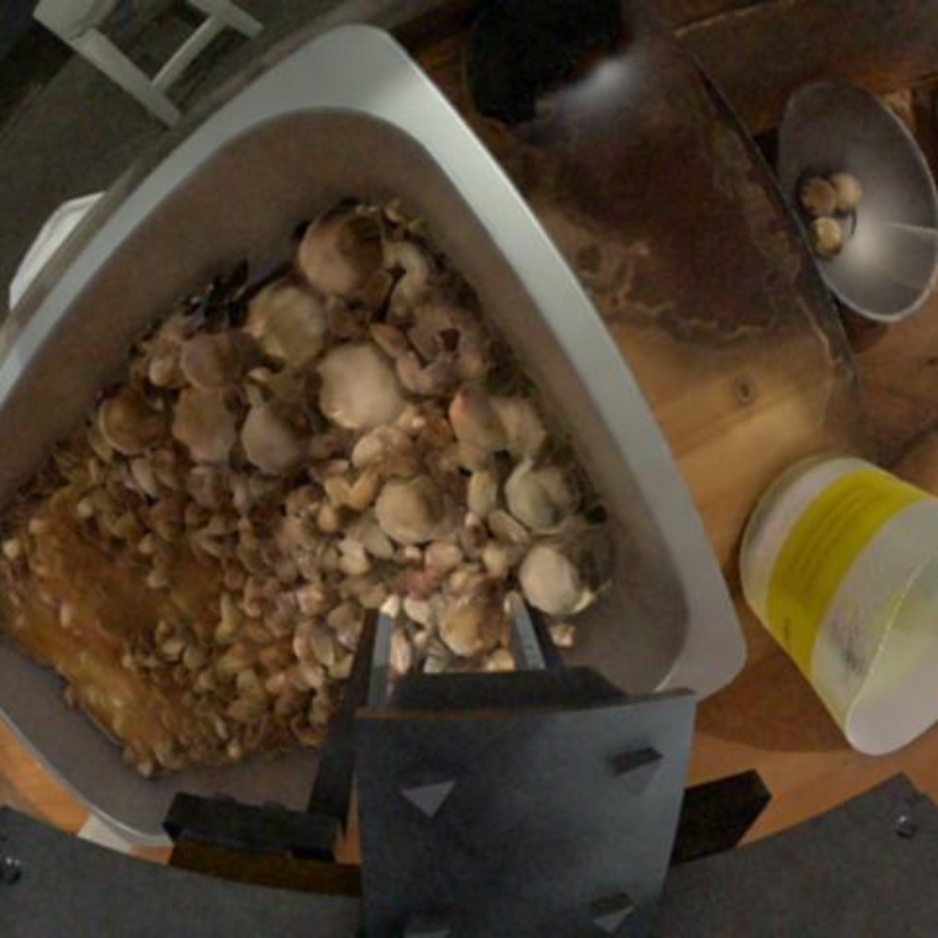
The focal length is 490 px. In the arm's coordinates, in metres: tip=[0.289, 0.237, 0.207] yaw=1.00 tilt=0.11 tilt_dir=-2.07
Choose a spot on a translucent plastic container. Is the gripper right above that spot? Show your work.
Translucent plastic container: at (894, 604)
Spot straight below the gripper: (465, 479)
Error right in the picture: about 0.218 m
Error up in the picture: about -0.026 m
Picture right, in the arm's axes = (cos(yaw), sin(yaw)) = (cos(1.00), sin(1.00)) = (0.540, 0.841)
Picture up, in the arm's axes = (-sin(yaw), cos(yaw)) = (-0.841, 0.540)
Move = error right * picture right + error up * picture up = 0.218 * (0.540, 0.841) + (-0.026) * (-0.841, 0.540) = (0.140, 0.169) m
Goal = tip + move = (0.289, 0.237) + (0.140, 0.169) = (0.429, 0.406) m
Distance to move = sqrt(0.140^2 + 0.169^2) = 0.219 m
Lined up (within 0.02 m)? 0.219 >= 0.02, so no
